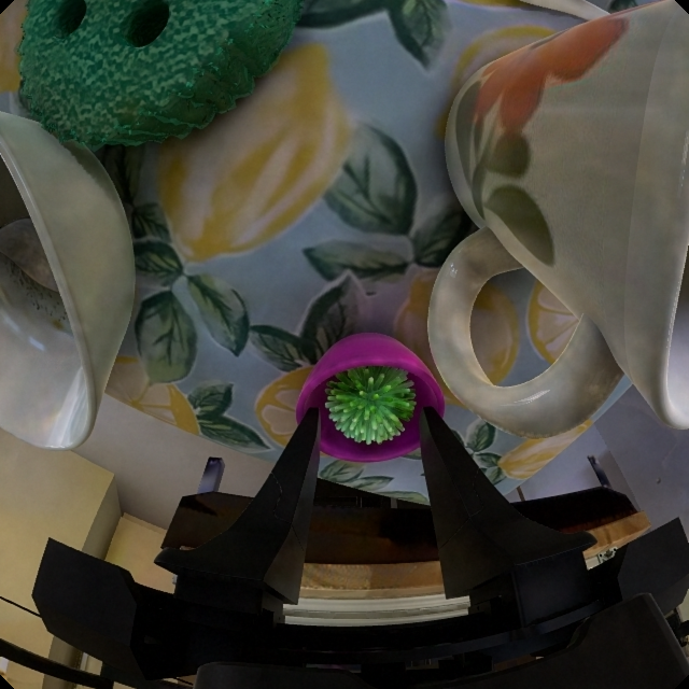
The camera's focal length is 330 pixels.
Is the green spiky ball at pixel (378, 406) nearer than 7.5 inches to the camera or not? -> Yes
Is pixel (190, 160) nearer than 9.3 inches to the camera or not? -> Yes
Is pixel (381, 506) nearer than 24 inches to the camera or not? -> No
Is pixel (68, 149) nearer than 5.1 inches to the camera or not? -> Yes
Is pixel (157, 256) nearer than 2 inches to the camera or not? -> No
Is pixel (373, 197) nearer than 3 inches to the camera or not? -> No
